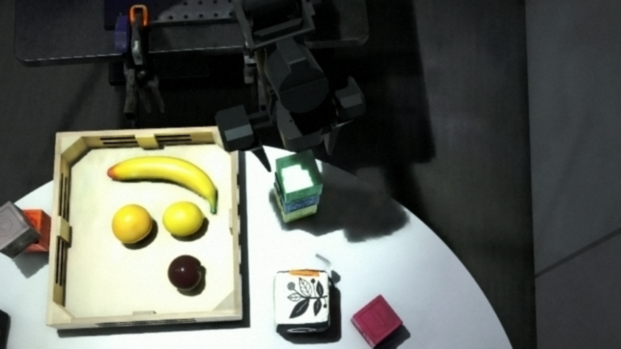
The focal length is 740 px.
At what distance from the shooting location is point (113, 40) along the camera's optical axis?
4.020 ft

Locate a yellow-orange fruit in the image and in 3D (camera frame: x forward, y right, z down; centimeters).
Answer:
(131, 216), at (109.3, -26.6, 6.2)

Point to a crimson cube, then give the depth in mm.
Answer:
(371,330), 1060 mm

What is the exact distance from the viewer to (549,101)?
185.4 centimetres

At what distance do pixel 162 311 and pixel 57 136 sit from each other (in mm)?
315

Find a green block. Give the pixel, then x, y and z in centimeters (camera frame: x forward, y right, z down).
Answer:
(303, 167), at (102.2, -1.0, -1.0)

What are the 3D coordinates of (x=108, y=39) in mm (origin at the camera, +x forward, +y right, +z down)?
(1226, -336, -226)

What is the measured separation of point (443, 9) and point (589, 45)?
22.19 inches

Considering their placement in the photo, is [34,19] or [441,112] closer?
[34,19]

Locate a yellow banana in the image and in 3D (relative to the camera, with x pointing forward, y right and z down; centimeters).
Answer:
(139, 167), at (114.2, -26.6, -1.1)

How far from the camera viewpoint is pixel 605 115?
59.56 inches

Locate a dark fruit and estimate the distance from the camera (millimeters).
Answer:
[190, 274], 1077 millimeters

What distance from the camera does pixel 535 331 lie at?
5.990 ft

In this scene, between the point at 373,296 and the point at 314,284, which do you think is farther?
the point at 373,296

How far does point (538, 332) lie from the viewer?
1816 mm

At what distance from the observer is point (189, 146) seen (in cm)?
119.0

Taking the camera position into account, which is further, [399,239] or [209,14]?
[209,14]

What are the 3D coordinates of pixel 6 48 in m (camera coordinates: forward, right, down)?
(2.020, -0.836, -0.345)

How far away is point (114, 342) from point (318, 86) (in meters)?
0.545

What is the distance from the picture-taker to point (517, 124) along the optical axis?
1.998 m

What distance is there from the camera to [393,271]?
1.141 meters

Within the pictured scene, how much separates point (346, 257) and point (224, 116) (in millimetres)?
342
